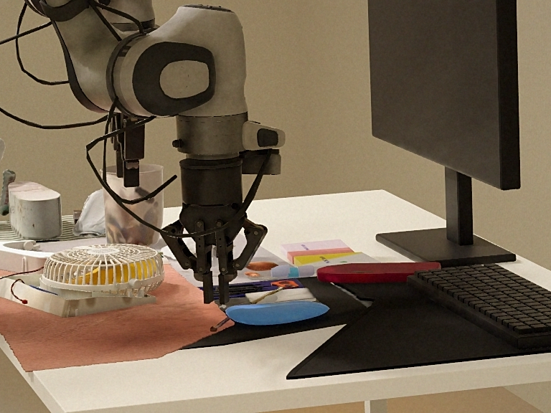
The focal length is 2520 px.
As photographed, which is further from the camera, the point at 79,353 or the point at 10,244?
the point at 10,244

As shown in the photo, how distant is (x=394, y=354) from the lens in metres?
2.95

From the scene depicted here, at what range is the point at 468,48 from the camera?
11.043ft

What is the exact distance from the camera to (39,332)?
314.4cm

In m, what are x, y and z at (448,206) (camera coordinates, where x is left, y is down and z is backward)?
(-0.246, 0.001, -3.583)

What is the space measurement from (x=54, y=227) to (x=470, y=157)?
719mm

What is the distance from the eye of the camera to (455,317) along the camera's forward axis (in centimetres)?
314.0

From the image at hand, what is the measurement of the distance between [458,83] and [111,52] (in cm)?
59.8

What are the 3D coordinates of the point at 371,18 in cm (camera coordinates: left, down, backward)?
(-14.4, -28.1, -376.6)

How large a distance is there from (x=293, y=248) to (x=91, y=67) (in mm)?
649

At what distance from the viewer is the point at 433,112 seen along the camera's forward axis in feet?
11.57

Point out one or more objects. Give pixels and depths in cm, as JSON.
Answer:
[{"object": "black desk mat", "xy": [375, 342], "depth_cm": 302.0}, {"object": "pink towel", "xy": [183, 316], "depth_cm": 319.7}, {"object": "monitor", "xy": [418, 91], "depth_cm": 358.2}, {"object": "keyboard", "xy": [486, 304], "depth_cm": 310.1}, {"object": "white fan", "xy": [136, 266], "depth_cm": 329.7}]

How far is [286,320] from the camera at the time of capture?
3.13 m

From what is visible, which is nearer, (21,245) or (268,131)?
(268,131)

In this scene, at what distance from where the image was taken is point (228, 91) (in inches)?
119.78

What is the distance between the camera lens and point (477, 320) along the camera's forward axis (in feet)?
10.08

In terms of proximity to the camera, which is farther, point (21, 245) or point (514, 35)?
point (21, 245)

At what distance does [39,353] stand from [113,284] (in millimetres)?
266
